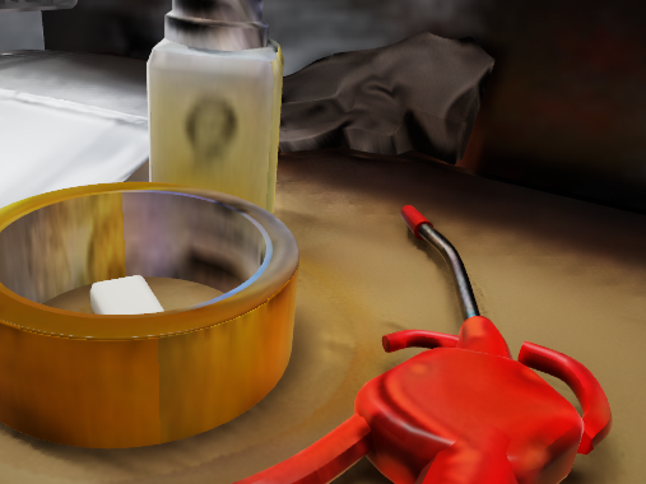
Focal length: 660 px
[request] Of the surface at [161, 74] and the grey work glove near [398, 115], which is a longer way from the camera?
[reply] The grey work glove near [398, 115].
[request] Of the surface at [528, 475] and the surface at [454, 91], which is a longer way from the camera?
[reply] The surface at [454, 91].
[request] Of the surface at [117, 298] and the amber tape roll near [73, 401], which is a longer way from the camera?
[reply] The surface at [117, 298].
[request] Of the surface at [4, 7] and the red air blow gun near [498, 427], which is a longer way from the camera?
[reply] The surface at [4, 7].
